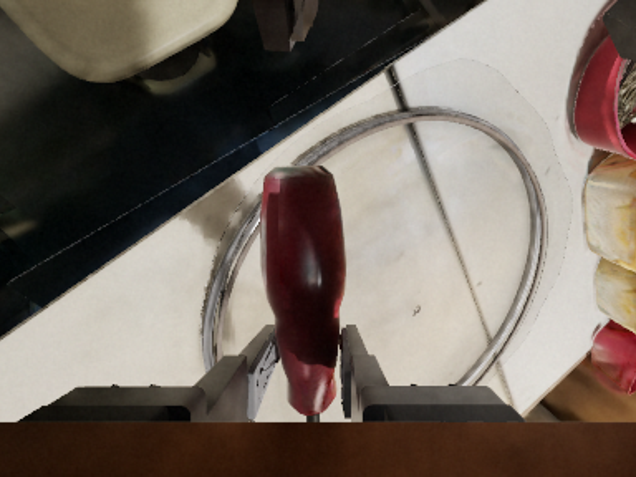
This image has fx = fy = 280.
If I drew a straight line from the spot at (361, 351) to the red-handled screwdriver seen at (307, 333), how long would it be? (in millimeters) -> About 20 millimeters
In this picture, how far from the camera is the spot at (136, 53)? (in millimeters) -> About 431 millimeters
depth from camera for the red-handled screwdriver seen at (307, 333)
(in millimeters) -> About 97 millimeters
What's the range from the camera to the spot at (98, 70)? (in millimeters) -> About 424 millimeters
